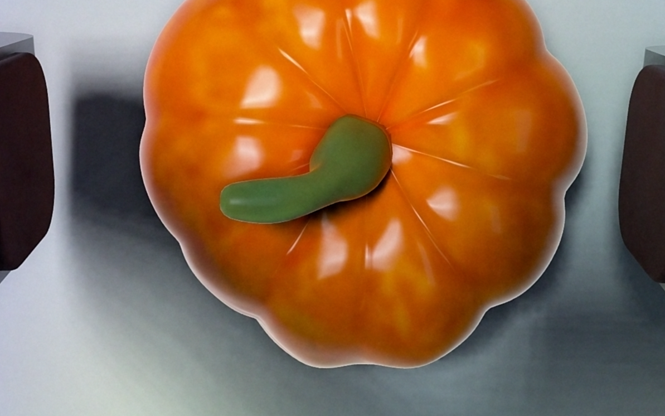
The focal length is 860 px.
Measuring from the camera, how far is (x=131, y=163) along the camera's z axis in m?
0.190

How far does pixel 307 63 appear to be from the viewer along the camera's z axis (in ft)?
0.450

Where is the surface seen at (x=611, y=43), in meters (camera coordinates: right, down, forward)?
(0.061, -0.036, 0.187)

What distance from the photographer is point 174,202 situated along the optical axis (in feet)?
0.473

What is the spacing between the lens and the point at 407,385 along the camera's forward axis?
0.195 meters

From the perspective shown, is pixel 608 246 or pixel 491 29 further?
pixel 608 246

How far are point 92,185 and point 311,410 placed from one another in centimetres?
7.1

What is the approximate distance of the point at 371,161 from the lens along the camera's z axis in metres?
0.133

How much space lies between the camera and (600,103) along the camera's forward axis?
0.618ft

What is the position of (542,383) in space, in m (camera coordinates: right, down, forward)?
(0.048, 0.040, 0.195)

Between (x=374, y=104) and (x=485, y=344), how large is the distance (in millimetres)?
77

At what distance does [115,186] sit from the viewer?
0.190m

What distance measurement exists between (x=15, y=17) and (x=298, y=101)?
8.3 centimetres

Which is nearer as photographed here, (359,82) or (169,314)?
(359,82)

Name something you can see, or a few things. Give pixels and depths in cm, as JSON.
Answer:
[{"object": "orange pumpkin", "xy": [369, 146], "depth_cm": 13.3}]

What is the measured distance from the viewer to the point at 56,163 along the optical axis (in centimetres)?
19.0

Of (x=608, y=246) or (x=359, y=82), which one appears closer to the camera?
(x=359, y=82)

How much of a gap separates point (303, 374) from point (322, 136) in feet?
0.243
